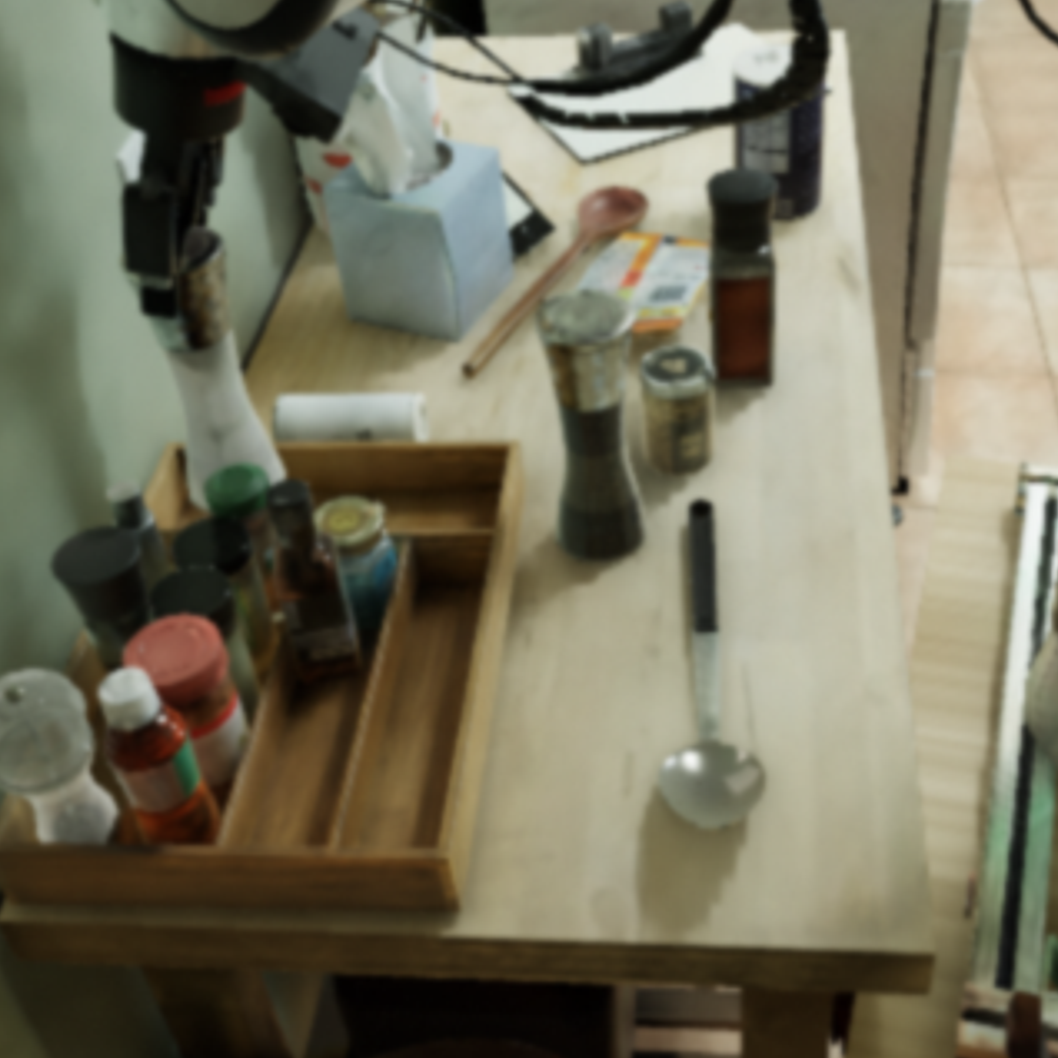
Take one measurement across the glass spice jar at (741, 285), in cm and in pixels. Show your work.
Physical size ≈ 18.1 cm
Endpoints: (741, 166), (741, 389)
Size in the image = 389 - 166 = 223 px
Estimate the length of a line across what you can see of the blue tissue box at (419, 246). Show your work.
Physical size ≈ 15.4 cm
Endpoints: (336, 263), (508, 229)
Size in the image = √((508 - 336)² + (263 - 229)²) = 175 px
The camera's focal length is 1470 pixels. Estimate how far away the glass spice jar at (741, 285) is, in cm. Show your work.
Distance = focal length × physical size / size in the image = 1470 × 18.1 / 223 = 119.3 cm
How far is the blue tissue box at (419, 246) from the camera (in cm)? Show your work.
Distance = focal length × physical size / size in the image = 1470 × 15.4 / 175 = 129.4 cm
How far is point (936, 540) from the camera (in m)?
1.18
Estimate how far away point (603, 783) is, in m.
0.90
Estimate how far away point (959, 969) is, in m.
0.90
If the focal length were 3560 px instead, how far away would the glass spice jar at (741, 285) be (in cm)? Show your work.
Distance = focal length × physical size / size in the image = 3560 × 18.1 / 223 = 289.0 cm
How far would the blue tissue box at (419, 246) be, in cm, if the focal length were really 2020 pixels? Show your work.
Distance = focal length × physical size / size in the image = 2020 × 15.4 / 175 = 177.8 cm
